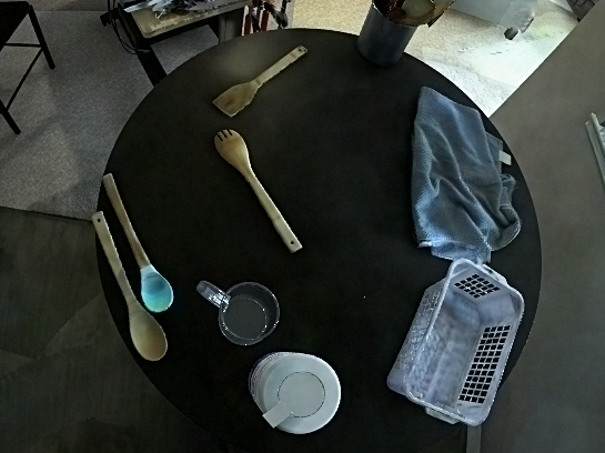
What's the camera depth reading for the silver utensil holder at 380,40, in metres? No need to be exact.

Approximately 0.86 metres.

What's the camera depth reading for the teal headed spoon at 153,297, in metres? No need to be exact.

Approximately 0.64 metres.

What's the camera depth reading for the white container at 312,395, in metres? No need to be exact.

Approximately 0.46 metres.

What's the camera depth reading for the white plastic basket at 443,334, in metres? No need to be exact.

Approximately 0.73 metres.

